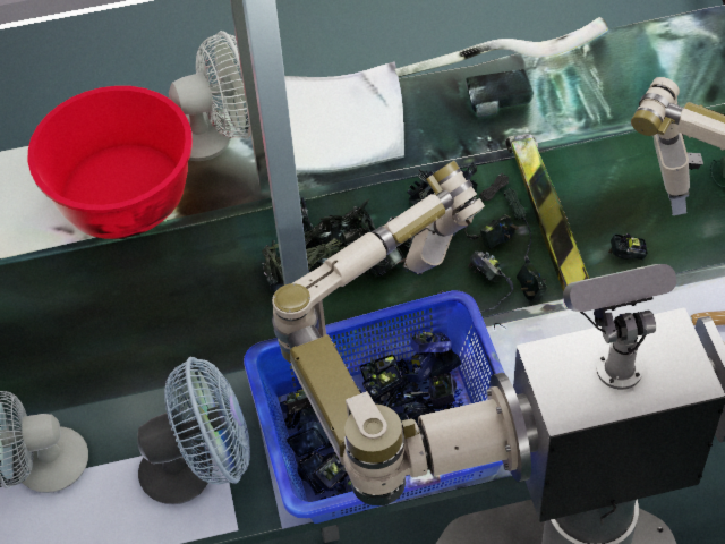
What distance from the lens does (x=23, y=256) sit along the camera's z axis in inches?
118.50

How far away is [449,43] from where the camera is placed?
4.447 metres

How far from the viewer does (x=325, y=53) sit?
14.575 feet

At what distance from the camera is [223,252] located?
118.12 inches

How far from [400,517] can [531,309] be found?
83.3 centimetres

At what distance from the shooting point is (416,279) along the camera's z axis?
293.5 cm

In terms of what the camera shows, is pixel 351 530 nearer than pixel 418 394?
No

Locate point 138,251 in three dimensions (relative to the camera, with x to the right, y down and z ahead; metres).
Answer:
(-0.485, -0.045, 3.012)

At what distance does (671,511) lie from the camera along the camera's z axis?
3.435 m

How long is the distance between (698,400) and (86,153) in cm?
164.6

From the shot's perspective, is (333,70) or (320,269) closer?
(320,269)

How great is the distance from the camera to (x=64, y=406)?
109.58 inches

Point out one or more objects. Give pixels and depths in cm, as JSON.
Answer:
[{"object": "desk fan", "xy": [172, 450], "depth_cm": 253.2}, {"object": "black electronic module", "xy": [529, 285], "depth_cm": 287.5}, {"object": "red tub", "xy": [94, 167], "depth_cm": 313.5}, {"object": "blue plastic basket", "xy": [446, 307], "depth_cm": 272.6}]

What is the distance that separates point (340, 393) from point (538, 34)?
8.234 ft

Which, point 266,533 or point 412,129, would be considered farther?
point 412,129

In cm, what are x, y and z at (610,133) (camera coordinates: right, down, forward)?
(56.1, -31.5, 315.2)

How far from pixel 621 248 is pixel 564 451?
0.958m

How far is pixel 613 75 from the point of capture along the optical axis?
3263 millimetres
